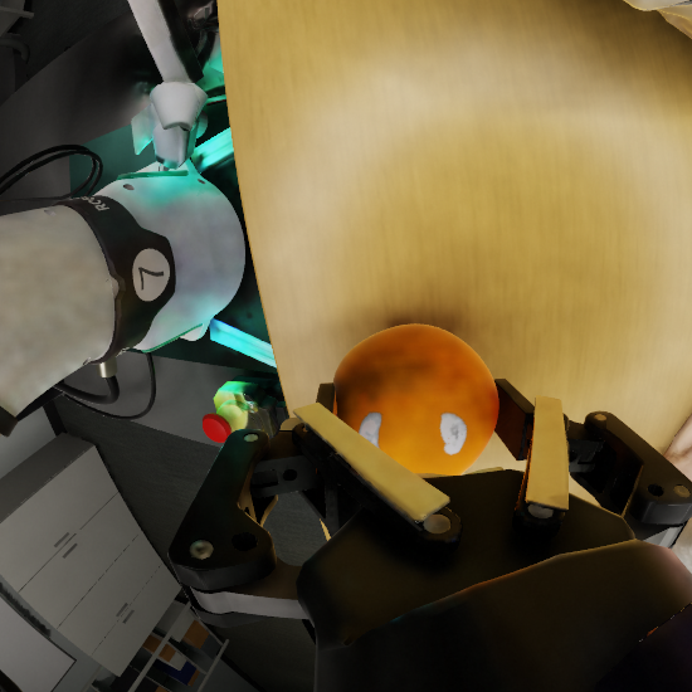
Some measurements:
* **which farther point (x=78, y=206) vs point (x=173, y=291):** point (x=173, y=291)
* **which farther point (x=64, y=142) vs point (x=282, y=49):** point (x=64, y=142)
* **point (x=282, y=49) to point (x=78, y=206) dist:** 15.3 centimeters
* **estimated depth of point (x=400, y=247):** 17.8 centimeters
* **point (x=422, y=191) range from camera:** 16.4 centimeters
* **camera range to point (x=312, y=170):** 17.3 centimeters
